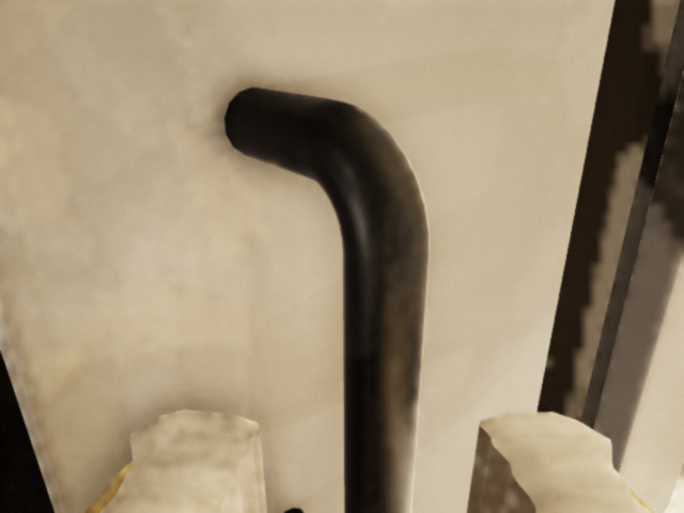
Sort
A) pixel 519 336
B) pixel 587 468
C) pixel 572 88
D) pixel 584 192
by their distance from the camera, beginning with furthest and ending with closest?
pixel 584 192
pixel 519 336
pixel 572 88
pixel 587 468

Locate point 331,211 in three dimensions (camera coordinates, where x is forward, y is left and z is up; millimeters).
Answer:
(89, 2, 8)

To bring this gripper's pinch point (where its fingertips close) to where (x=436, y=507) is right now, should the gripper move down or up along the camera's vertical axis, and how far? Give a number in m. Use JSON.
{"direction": "down", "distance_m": 0.048}

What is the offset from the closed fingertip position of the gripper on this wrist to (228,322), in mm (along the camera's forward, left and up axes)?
(5, 22, 16)

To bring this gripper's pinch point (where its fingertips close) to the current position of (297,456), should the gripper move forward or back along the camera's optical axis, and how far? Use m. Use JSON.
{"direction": "forward", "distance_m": 0.027}

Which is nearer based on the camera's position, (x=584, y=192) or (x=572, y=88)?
(x=572, y=88)

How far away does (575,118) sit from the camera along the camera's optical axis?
12.9cm

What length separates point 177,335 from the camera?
78 millimetres

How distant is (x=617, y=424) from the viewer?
264mm

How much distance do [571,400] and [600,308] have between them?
0.288 ft

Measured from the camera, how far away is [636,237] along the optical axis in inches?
9.72

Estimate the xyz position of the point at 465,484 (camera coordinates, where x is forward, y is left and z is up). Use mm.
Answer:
(158, -39, -71)

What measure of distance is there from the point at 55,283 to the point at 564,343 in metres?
0.40

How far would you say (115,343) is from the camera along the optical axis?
0.07 m

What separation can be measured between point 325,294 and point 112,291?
0.04 meters

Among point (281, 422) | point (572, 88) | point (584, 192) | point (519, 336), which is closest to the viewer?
point (281, 422)

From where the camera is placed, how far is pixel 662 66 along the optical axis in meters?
0.30

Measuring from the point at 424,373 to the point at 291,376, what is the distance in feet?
0.14

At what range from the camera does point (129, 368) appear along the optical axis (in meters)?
0.07

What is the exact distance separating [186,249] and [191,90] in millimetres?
22

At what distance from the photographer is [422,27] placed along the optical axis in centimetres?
8.9

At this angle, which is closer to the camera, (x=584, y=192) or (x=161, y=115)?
(x=161, y=115)

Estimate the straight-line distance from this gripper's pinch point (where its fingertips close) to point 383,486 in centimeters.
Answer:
1.2

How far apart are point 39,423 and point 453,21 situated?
3.67 inches

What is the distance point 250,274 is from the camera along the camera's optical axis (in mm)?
83

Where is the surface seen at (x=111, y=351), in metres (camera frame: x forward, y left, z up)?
(0.072, 0.033, -0.013)

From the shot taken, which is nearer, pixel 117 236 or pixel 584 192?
pixel 117 236
